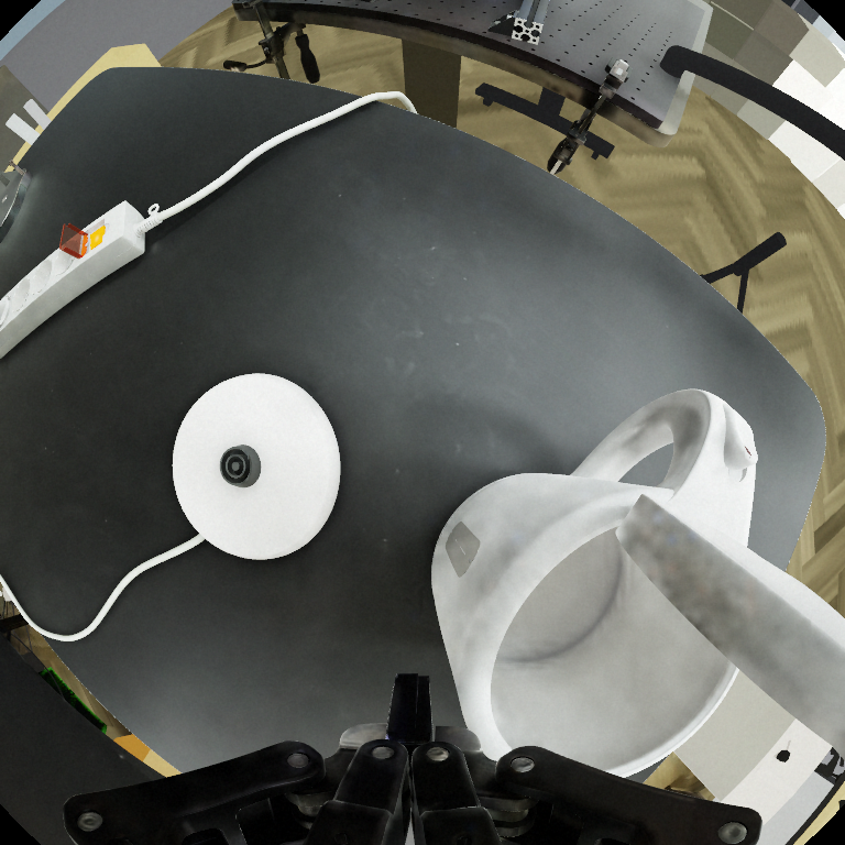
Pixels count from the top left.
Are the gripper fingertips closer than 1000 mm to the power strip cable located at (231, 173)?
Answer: yes
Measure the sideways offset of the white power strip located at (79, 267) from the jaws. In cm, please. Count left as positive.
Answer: 32.5
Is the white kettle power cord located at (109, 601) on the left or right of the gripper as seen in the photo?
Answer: left
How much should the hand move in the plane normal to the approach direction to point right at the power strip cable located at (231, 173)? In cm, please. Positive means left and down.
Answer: 17.3, -33.6
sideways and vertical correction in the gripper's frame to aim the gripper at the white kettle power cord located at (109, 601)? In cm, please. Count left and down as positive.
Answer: 28.0, 5.6
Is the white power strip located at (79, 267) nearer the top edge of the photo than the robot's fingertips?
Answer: yes
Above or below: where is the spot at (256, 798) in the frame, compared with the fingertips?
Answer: below
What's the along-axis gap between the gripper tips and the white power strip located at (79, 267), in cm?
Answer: 12.0
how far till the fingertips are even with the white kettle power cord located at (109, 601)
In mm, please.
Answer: 147
